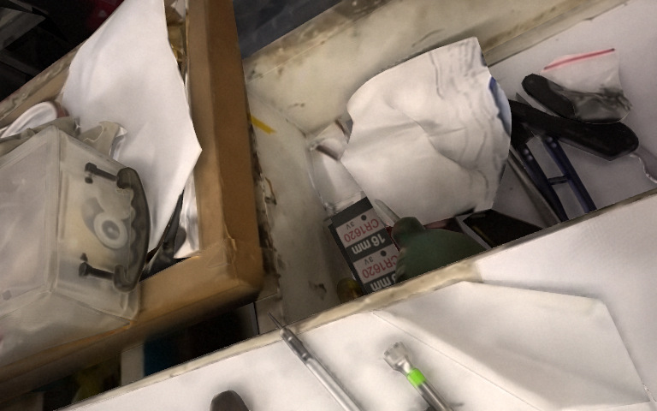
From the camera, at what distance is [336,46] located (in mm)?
355

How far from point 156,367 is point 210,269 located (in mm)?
92

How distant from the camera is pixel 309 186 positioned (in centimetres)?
39.8

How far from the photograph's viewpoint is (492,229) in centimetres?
34.3

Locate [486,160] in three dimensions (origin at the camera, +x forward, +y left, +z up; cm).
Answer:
(34.9, -9.0, 2.6)

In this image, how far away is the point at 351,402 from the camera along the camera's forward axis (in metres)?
0.188

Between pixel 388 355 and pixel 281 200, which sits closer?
pixel 388 355

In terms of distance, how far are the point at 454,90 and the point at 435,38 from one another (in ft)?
0.123

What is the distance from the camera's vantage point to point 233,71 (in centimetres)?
35.5

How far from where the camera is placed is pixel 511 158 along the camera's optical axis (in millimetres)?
360

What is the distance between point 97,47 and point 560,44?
0.283 metres

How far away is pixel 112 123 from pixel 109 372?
170mm

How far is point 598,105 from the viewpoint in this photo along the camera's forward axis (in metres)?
0.334

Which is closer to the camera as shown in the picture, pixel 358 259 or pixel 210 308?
pixel 210 308

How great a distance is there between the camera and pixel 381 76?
0.374 metres

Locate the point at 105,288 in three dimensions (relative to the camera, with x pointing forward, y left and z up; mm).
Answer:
(291, 106, -39)

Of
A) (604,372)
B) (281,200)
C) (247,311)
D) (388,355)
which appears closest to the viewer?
(604,372)
